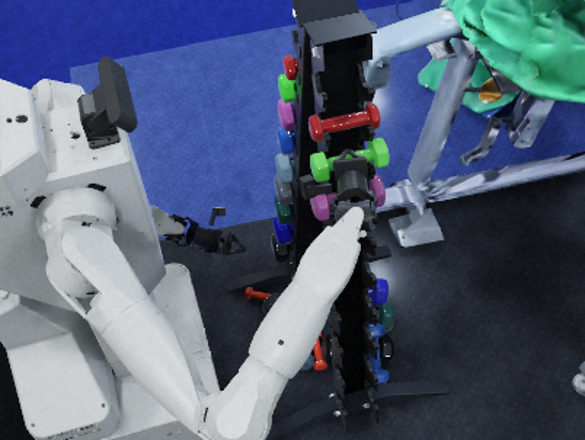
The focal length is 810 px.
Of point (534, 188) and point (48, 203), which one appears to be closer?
point (48, 203)

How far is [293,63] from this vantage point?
172.5 cm

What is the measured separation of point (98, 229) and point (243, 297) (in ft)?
3.72

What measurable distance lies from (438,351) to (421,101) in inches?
42.31

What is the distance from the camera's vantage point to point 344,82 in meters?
1.65

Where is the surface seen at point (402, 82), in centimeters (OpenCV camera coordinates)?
(43.2, -54.1, 320.8)

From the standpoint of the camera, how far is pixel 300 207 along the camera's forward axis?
7.338ft

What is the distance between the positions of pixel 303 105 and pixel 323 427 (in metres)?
1.04

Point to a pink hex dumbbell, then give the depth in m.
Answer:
(287, 120), 1.895 m

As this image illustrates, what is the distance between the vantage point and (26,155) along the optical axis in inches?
57.99

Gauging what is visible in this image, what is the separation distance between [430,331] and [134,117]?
1377mm

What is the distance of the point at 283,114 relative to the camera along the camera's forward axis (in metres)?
1.89

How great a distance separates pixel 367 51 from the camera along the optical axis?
1542 millimetres

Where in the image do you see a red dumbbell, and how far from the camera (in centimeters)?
[313, 128], 161.9 centimeters

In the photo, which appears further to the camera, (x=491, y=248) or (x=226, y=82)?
(x=226, y=82)

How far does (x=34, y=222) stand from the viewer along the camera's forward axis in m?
1.62

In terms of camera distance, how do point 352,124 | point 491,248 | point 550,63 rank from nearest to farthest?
point 352,124 < point 550,63 < point 491,248

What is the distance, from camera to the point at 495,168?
2.93 m

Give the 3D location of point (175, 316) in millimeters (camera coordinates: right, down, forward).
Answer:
(-340, 280, 2339)

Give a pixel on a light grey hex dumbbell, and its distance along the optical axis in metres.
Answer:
(281, 160), 2.092 metres
